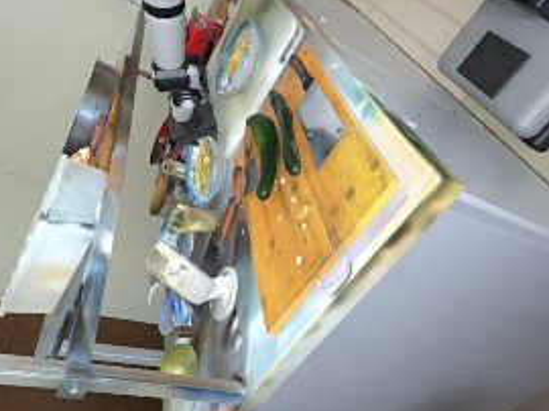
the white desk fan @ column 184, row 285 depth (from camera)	803 mm
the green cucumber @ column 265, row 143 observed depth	845 mm
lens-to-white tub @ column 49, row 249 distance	803 mm
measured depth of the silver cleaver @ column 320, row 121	740 mm
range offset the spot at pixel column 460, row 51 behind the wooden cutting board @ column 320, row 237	660 mm
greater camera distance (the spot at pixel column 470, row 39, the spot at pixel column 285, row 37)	The spot at pixel column 470, row 39
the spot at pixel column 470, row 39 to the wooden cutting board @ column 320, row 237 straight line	1027 mm
